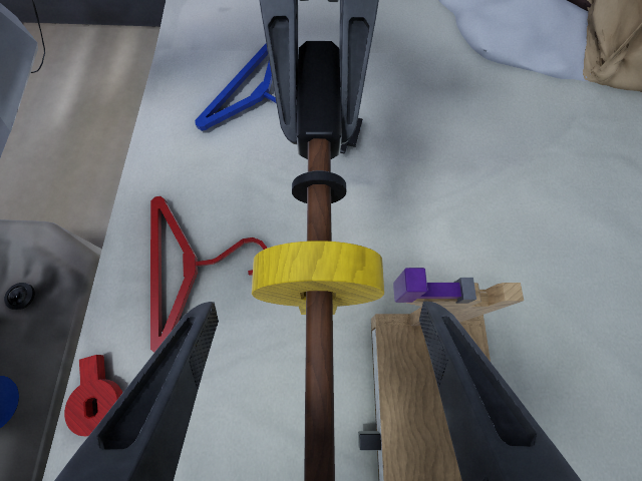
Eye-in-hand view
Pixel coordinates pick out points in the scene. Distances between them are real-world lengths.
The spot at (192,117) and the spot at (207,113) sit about 33 millimetres from each other.
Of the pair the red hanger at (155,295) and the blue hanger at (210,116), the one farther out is the blue hanger.
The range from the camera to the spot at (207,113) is 487 millimetres.
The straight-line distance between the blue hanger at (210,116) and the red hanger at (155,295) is 244 millimetres.
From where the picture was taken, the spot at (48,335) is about 542 millimetres away.
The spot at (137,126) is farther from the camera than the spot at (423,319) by 381 millimetres.
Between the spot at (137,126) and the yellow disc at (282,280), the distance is 488 millimetres.
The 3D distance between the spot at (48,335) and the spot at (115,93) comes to 764 millimetres.
